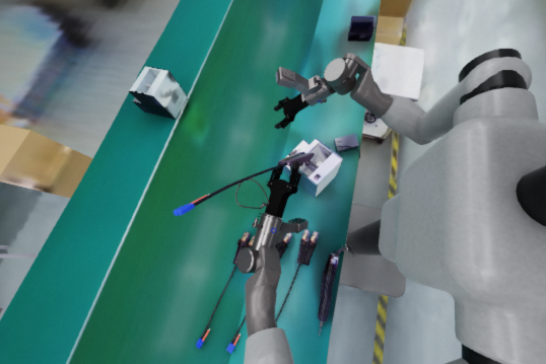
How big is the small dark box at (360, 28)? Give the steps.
Real size ≈ 11.4 cm
Endpoints: (349, 28), (374, 28)
Apparent size = 374 − 349 = 25 px
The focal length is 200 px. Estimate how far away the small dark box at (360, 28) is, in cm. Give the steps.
Distance from the camera = focal length × real size / apparent size = 200 × 11.4 / 25 = 91.2 cm
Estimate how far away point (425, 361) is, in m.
1.18
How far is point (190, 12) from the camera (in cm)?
115.5
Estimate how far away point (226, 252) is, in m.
0.73
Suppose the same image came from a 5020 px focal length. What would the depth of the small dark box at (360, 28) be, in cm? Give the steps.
Distance from the camera = focal length × real size / apparent size = 5020 × 11.4 / 25 = 2289.1 cm
